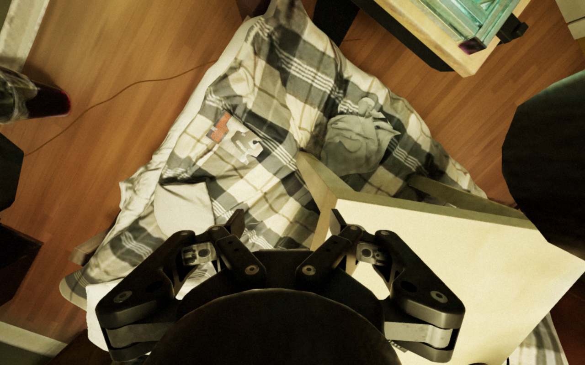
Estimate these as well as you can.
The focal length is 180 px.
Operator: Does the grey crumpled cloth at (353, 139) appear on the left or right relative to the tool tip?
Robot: right
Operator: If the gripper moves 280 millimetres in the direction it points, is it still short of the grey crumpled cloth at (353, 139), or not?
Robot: yes
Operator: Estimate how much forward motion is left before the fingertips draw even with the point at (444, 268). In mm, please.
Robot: about 97 millimetres
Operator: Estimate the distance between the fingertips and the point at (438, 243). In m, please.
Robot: about 0.278 metres
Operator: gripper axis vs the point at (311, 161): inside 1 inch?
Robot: no
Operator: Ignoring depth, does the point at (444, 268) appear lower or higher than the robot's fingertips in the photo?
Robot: lower
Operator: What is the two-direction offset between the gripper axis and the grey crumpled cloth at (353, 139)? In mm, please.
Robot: right by 184 millimetres, then up by 69 millimetres
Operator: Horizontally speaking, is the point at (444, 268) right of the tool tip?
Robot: yes
